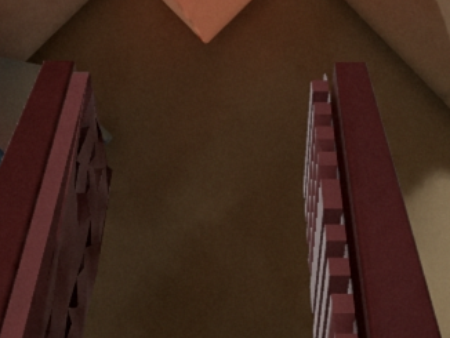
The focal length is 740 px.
[request] Would a move to the left bring the gripper in line with the spot at pixel (149,202)?
[reply] yep
[request] distance left right from fingers to the spot at pixel (185,295)?
[reply] Laterally, the spot at pixel (185,295) lies away from the gripper tips by 0.024 meters left.
[request] How far should the end effector advance along its axis to be level with the spot at pixel (185,295)?
[reply] Looking down the gripper's axis, the fingertips are behind the spot at pixel (185,295) by 0.117 meters.
[request] How far back from the lens is the spot at pixel (149,202)?
[reply] As far as I can tell, the spot at pixel (149,202) is 0.334 meters from the camera.
